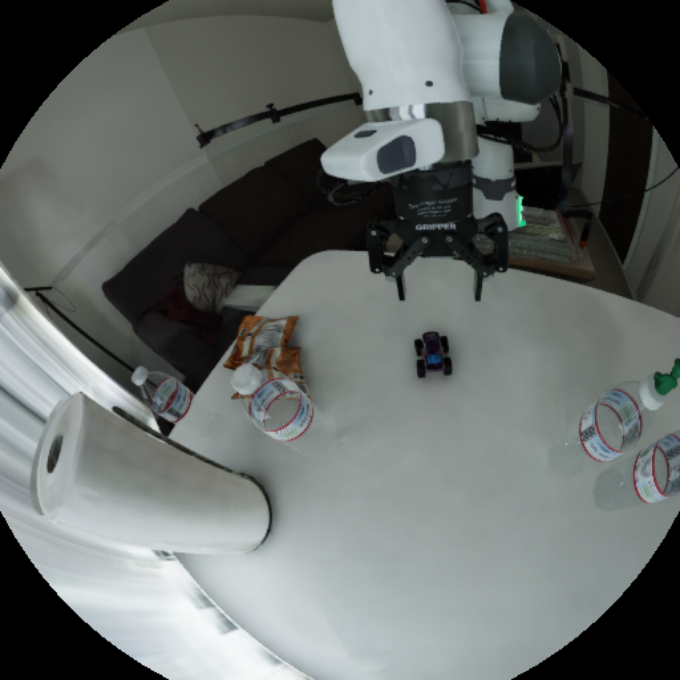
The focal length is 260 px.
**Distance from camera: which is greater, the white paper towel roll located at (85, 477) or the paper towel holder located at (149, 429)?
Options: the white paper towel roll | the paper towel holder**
the paper towel holder

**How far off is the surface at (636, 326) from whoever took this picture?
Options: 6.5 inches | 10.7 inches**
10.7 inches

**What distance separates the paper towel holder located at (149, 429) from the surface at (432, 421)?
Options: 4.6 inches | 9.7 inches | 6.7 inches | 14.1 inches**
14.1 inches

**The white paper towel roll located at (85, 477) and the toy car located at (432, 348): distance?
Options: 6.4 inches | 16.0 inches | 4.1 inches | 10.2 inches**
16.0 inches

